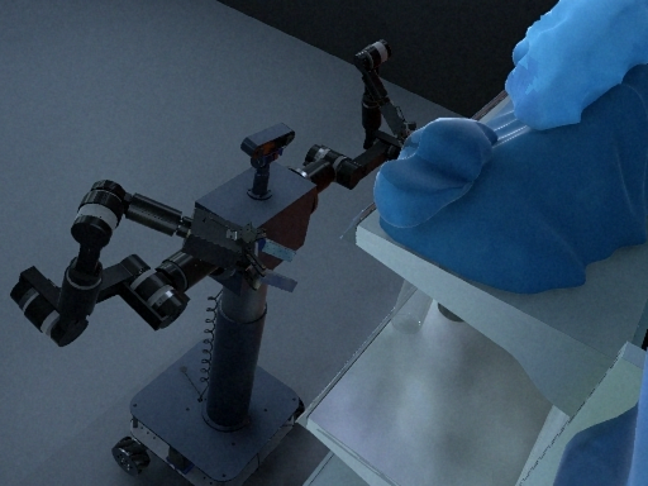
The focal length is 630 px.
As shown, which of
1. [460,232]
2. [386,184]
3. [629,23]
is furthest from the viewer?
[629,23]

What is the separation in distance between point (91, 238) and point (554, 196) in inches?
26.78

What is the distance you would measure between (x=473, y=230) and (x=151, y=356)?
7.770 ft

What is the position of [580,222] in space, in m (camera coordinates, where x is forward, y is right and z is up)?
(0.767, 0.310, 0.025)

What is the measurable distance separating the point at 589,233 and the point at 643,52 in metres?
0.26

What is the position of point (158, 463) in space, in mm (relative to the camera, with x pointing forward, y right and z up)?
(2438, -636, -850)

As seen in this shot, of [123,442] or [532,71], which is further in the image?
[123,442]

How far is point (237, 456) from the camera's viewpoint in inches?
87.78

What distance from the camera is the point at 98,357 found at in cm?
274.9

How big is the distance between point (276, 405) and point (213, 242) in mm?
1494

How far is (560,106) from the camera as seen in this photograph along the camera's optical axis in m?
0.76

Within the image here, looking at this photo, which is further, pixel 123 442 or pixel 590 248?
pixel 123 442

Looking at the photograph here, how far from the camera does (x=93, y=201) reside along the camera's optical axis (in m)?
0.99

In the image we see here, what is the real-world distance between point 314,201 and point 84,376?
4.738ft

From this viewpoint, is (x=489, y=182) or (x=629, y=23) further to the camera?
(x=629, y=23)

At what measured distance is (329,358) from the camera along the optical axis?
2980 millimetres

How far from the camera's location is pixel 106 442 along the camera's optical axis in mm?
2465

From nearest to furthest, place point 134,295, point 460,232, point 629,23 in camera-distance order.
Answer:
point 460,232, point 629,23, point 134,295

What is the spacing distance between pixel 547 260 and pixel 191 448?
181.3 cm

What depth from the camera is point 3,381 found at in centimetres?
257.9

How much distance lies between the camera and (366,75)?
1867 millimetres

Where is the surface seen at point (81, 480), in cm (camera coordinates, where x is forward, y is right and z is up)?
(233.6, -89.4, -87.5)

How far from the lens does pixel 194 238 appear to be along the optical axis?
104.9cm
